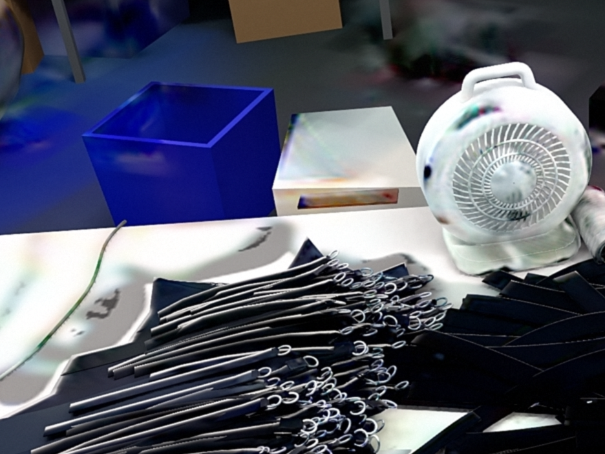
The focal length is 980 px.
The white desk fan at x=538, y=152 or the point at x=379, y=143: which one is farther away from the camera?
The point at x=379, y=143
What's the distance to the point at x=580, y=439 from the camera position? A rough figure will do.
117 cm
Which is further off, the point at x=25, y=387 or the point at x=358, y=206?
The point at x=358, y=206
How far is the point at x=553, y=443 from me, looking through this camera? A rough figure will do.
118 cm
What depth does the camera see the point at x=547, y=308 at? A rough figure will do.
137 cm
How much distance lies between the point at x=25, y=387 and the white desk fan at x=538, y=152, point to point? A rough figure will do.
83 cm
Camera-to-point at x=194, y=361 range? A rough figure will do.
134 cm
